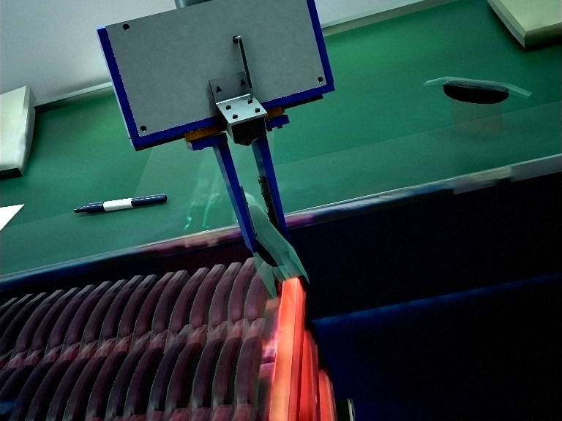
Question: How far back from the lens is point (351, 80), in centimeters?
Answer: 104.9 cm.

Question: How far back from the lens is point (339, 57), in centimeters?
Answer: 115.7 cm.

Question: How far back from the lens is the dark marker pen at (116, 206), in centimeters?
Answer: 86.7 cm.

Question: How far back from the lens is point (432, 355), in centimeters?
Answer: 152.9 cm.

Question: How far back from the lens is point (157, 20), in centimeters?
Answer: 44.0 cm.

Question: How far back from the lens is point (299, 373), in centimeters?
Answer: 67.9 cm.

